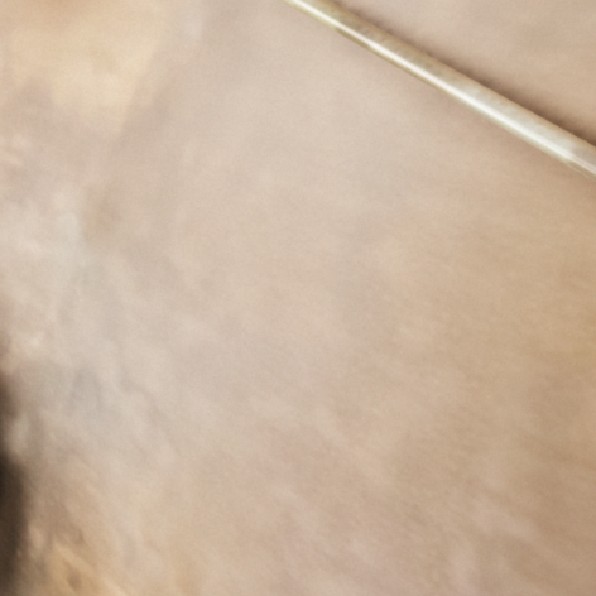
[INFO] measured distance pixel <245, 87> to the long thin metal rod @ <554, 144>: 7.2 centimeters
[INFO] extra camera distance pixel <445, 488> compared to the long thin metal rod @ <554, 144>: 2.8 centimeters
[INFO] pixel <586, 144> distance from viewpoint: 11.7 centimeters
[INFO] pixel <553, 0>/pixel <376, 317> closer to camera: Pixel <553, 0>
